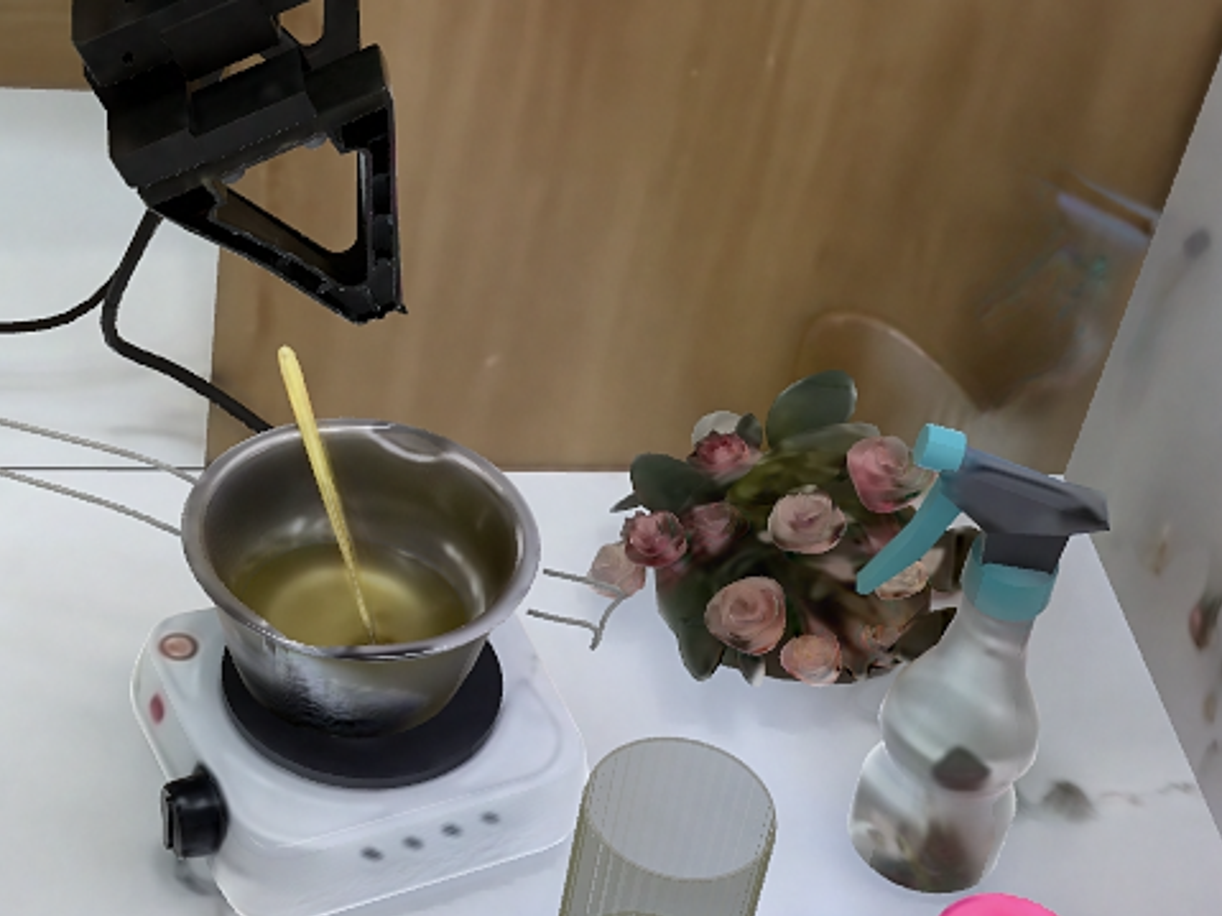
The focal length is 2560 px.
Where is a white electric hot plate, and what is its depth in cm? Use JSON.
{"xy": [424, 822], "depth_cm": 86.4}
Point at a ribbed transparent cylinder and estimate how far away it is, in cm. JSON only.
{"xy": [654, 805], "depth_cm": 86.3}
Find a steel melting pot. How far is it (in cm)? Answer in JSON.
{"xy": [468, 524], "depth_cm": 89.7}
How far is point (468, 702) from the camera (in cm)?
89.3
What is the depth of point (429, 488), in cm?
90.5
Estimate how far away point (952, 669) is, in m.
0.862
